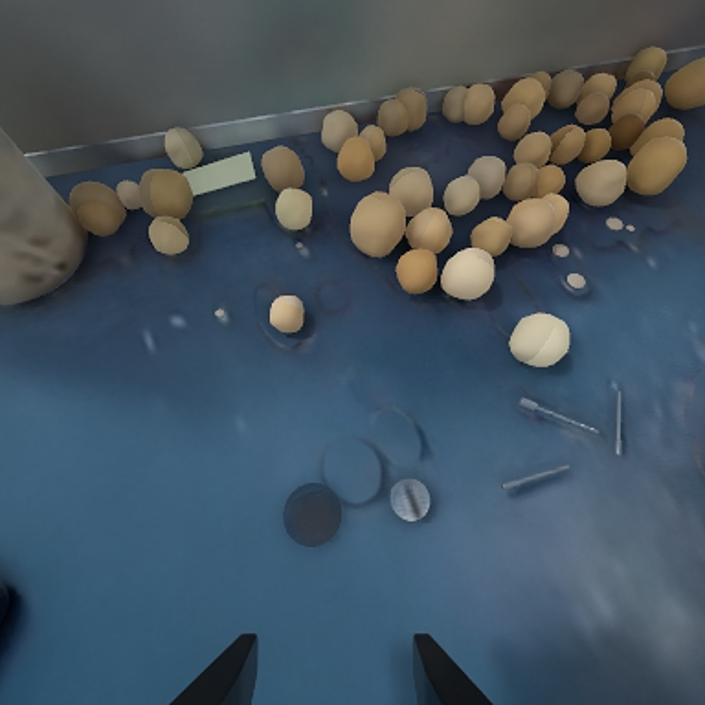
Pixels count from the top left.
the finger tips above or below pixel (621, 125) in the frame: below
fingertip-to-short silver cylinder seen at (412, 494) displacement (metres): right by 0.036, up by 0.007, forward by 0.091
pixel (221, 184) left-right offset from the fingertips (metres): left by 0.095
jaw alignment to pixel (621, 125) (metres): right by 0.222, up by 0.262
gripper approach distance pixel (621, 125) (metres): 0.189
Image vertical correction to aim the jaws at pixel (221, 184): up
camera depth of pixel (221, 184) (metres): 0.280
